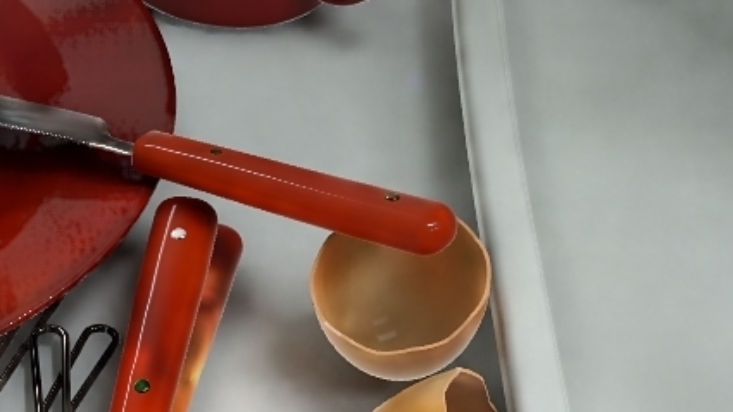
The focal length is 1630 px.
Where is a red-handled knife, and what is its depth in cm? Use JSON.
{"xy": [319, 190], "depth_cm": 40.6}
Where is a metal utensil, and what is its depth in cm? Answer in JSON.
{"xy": [12, 364], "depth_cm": 41.4}
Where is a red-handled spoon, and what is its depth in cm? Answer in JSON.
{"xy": [183, 257], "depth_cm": 41.6}
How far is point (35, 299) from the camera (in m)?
0.40
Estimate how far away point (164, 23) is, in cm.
53.0
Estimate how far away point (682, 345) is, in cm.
43.9
